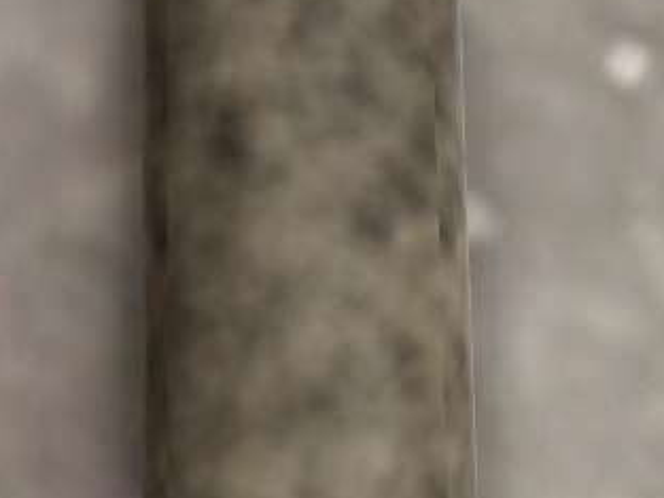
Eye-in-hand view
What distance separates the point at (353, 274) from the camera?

112 mm

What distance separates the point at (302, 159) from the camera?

112 mm

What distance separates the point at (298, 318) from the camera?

111 mm

